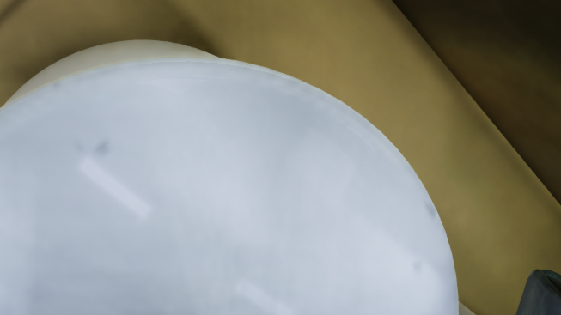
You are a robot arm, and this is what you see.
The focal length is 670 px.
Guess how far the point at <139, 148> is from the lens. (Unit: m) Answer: approximately 0.088 m
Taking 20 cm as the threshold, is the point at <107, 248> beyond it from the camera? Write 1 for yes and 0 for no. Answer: 0
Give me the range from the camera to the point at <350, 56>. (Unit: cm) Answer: approximately 18.3 cm
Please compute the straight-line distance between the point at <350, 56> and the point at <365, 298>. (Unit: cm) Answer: approximately 9.5 cm
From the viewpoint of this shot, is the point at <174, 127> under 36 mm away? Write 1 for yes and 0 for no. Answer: 0
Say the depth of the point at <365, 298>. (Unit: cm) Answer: approximately 10.1 cm
